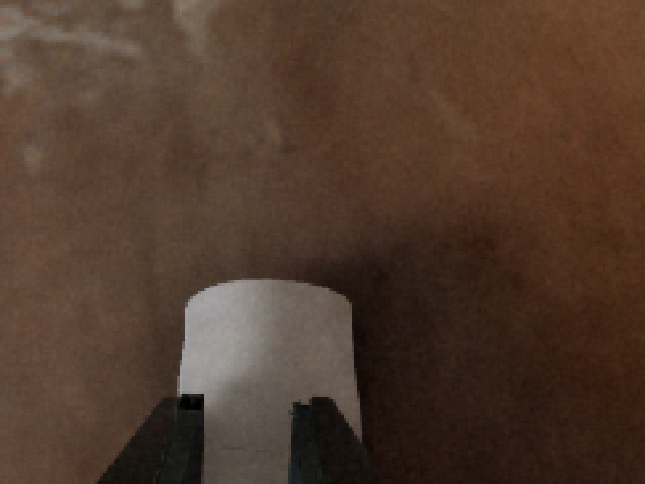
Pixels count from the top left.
**dist pixel column 368, row 194 to pixel column 500, row 472? Report lengths in mm. Answer in JSON.**
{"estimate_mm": 52}

**Tell me the distance between the camera and pixel column 411, row 390. Report lengths in mm. Answer in JSON.**
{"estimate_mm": 133}

**So how far is pixel column 614, row 210 from pixel column 67, row 67? Report lengths in mm. Answer in JSON.**
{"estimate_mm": 109}

**What's the z-distance of pixel column 614, row 210 from the camera? Report lengths in mm. Answer in JSON.**
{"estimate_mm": 148}

**How far does pixel column 545, row 220 lie from the point of view of this shot? Report lengths in mm. Answer in JSON.**
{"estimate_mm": 146}

**Pixel column 25, row 122: less than 100 mm from camera? Answer in JSON.**
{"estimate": false}

